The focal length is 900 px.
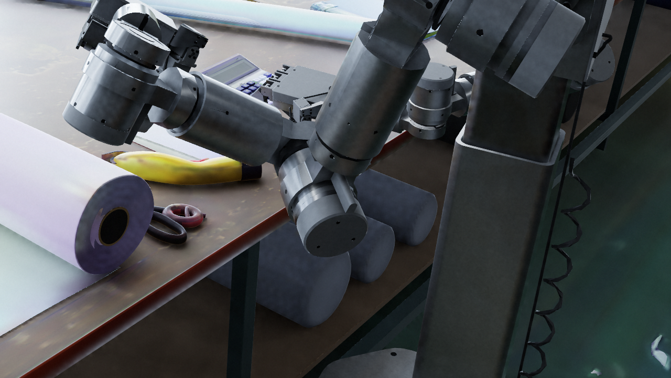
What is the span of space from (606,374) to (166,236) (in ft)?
5.34

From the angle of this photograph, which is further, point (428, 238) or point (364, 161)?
point (428, 238)

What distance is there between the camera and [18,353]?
107.7 cm

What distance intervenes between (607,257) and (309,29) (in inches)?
59.51

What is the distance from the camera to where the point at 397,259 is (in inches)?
101.82

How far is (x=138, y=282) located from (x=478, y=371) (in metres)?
0.55

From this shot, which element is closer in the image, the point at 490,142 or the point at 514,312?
the point at 490,142

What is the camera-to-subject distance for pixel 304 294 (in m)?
2.15

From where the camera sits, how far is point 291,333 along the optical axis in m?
2.25

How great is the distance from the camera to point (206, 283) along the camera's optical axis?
7.855ft

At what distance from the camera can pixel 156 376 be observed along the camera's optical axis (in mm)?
2062

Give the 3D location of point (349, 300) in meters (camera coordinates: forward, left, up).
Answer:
(2.392, -0.037, -0.294)

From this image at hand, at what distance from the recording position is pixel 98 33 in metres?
1.09

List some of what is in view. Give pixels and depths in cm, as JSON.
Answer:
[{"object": "scissors", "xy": [191, 221], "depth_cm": 134.7}]

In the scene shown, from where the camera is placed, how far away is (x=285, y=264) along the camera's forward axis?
7.141 feet

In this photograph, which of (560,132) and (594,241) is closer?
(560,132)

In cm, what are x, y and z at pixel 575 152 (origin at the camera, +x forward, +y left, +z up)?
(333.8, -88.9, 13.5)

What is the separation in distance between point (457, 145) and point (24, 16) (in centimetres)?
124.3
